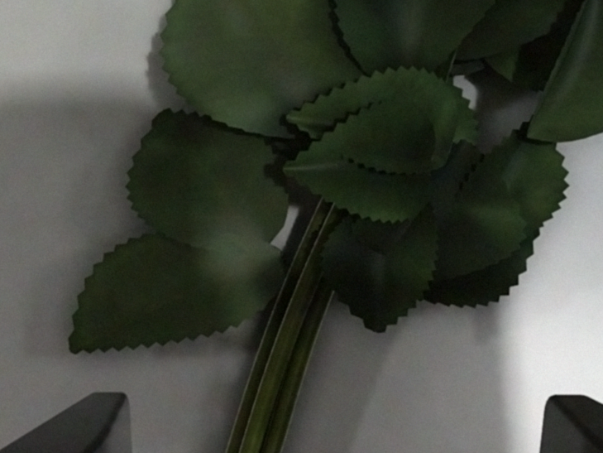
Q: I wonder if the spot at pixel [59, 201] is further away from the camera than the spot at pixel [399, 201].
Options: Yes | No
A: Yes
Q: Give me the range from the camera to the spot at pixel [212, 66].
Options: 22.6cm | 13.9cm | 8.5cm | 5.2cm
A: 22.6cm
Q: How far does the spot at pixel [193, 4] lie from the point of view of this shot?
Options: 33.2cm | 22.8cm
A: 22.8cm
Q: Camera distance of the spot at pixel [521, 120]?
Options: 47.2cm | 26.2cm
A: 26.2cm
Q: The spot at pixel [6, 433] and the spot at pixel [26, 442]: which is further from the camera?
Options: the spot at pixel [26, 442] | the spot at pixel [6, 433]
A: the spot at pixel [6, 433]
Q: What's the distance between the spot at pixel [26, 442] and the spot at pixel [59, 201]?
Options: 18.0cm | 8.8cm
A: 18.0cm
